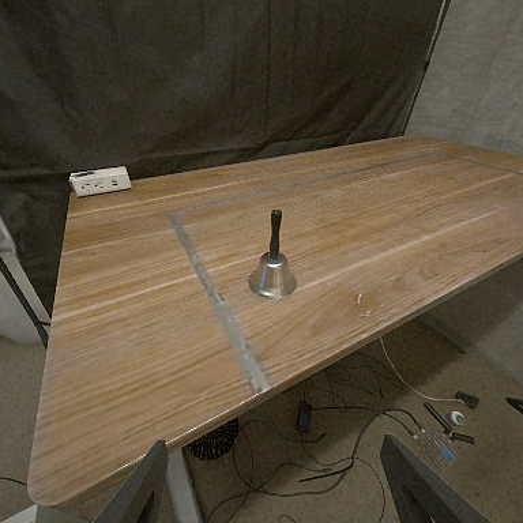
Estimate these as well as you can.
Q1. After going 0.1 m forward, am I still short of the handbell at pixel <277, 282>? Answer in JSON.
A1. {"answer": true}

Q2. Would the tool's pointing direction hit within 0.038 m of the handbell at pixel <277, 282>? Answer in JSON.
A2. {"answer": false}

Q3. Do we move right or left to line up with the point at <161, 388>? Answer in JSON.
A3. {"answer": "left"}

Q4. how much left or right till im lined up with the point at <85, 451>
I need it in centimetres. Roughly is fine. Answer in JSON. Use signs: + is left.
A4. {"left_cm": 16}

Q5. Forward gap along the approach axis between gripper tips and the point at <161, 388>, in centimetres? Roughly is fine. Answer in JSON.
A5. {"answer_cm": 14}

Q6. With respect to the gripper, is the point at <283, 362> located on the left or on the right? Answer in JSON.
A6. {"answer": "right"}

